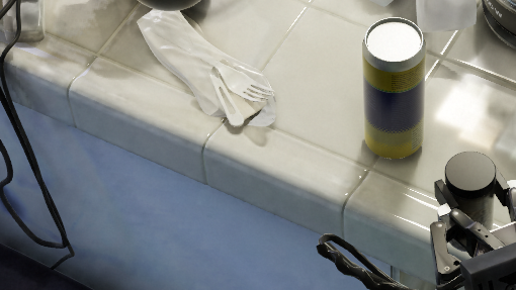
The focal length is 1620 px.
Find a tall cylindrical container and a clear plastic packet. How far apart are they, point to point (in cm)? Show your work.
Tall cylindrical container: pixel (388, 42), depth ≈ 143.6 cm
Clear plastic packet: pixel (175, 30), depth ≈ 161.0 cm
Gap in the image plane ≈ 21.4 cm
Depth gap = 161.0 - 143.6 = 17.4 cm
Straight-line distance = sqrt(gap in the image plane^2 + depth gap^2) = sqrt(21.4^2 + 17.4^2) = 27.6 cm
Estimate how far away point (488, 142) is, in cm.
155.2
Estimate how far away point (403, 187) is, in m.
1.524
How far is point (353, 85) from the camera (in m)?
1.592
